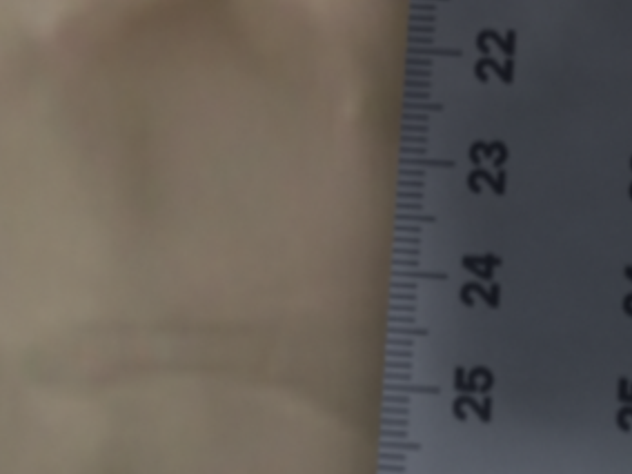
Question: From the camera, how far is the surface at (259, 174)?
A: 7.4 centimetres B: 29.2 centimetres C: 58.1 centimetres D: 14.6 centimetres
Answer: D: 14.6 centimetres

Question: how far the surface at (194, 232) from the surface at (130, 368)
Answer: 1.4 centimetres

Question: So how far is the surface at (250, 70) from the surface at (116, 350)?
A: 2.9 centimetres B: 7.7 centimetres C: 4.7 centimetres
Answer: A: 2.9 centimetres

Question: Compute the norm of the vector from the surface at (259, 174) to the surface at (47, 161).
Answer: 2.0 centimetres

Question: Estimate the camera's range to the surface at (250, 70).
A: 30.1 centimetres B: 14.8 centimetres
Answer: B: 14.8 centimetres

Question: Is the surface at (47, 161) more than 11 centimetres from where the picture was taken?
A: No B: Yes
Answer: B: Yes

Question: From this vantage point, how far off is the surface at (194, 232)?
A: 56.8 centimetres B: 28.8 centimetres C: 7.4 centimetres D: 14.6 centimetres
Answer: D: 14.6 centimetres

